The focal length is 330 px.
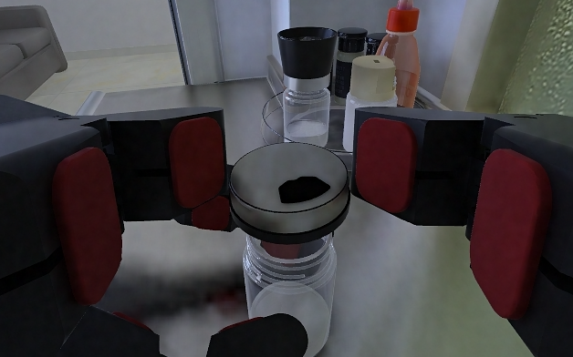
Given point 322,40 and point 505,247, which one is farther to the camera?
point 322,40

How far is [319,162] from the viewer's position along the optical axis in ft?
0.520

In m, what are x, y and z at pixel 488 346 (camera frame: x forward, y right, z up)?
(0.220, 0.132, -0.110)

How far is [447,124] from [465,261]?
21.1cm

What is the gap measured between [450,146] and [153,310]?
23.1 cm

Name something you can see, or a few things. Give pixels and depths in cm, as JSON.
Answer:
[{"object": "black grinder cap", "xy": [317, 46], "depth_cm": 31.8}, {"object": "beige cap", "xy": [380, 69], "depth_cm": 32.0}]

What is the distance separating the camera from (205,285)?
0.264 metres

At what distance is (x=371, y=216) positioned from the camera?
32.5 cm

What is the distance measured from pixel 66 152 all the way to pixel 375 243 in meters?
0.265

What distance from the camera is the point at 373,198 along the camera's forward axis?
13.5cm

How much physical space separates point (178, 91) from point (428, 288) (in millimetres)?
528

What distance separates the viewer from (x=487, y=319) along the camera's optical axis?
0.774ft

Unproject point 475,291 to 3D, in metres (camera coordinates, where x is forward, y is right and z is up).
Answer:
(0.254, 0.143, -0.086)

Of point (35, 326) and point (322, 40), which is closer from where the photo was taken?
point (35, 326)

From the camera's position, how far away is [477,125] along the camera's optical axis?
0.109m

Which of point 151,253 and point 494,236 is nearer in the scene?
point 494,236

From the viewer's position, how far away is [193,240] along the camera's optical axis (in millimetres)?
304

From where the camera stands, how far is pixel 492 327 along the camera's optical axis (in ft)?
0.758
